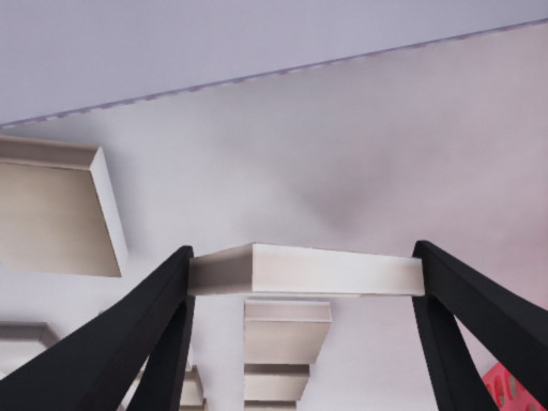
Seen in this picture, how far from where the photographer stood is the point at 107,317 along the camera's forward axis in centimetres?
7.1

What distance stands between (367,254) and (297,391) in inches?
7.07

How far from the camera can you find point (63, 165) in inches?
3.70

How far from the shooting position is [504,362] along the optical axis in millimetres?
68

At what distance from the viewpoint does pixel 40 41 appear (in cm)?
3.3

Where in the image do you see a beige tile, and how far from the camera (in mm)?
(295, 277), 79 mm

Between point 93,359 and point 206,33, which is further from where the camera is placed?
point 93,359

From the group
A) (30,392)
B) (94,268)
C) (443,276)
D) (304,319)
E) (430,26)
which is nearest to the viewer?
(430,26)

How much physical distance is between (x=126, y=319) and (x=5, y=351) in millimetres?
162

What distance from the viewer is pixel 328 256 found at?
0.280 ft

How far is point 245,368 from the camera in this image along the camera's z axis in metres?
0.217

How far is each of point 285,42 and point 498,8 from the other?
17mm

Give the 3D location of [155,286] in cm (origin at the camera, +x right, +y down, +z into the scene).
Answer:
(-2.6, 1.8, 8.3)

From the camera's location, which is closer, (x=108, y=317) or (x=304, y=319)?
(x=108, y=317)

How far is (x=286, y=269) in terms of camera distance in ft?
0.258

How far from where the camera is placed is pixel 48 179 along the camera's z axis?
9.6 centimetres

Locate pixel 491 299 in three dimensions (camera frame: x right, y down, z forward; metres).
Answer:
(0.041, 0.018, 0.073)
